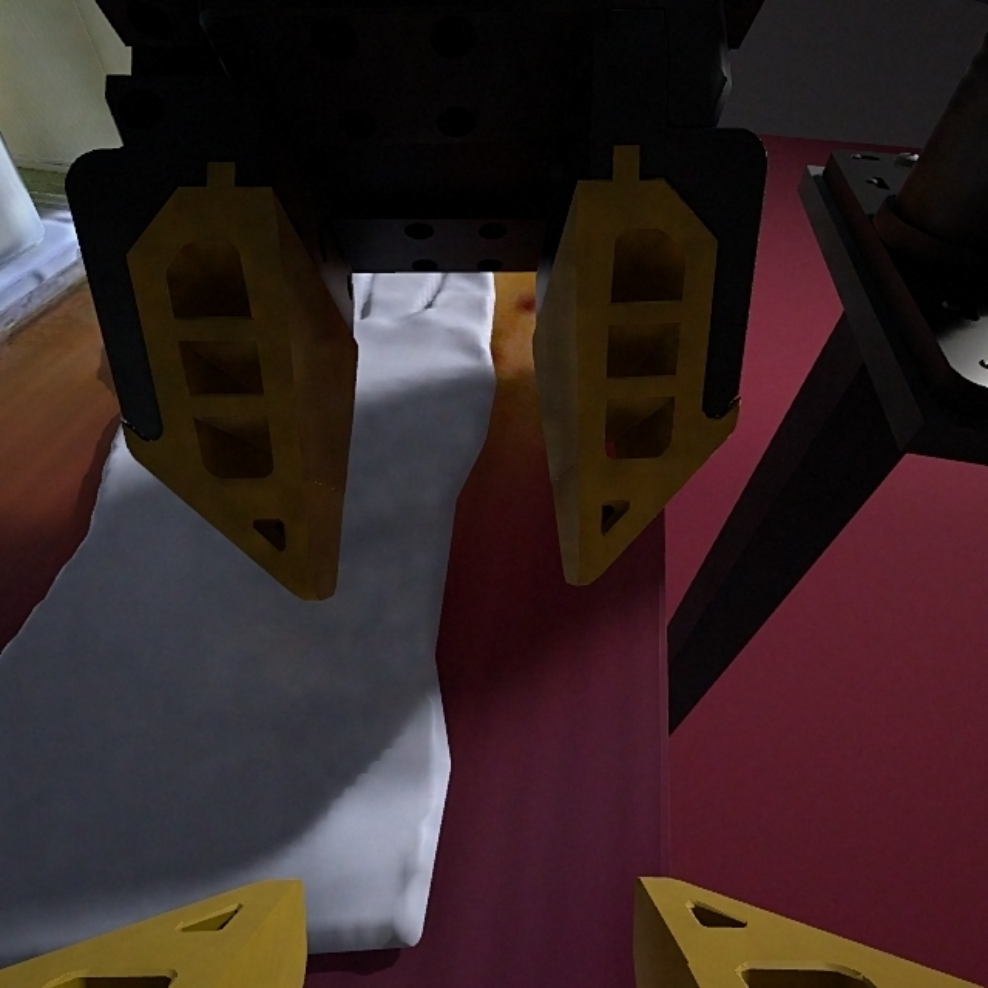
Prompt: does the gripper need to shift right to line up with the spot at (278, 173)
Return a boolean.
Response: False

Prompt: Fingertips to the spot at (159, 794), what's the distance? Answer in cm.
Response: 6.5 centimeters

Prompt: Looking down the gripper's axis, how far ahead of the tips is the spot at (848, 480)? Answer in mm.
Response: 215 millimeters

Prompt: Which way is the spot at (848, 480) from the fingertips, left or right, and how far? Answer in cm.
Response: 18.4 centimeters to the right

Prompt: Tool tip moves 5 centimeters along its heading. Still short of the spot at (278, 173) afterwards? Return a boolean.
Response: False

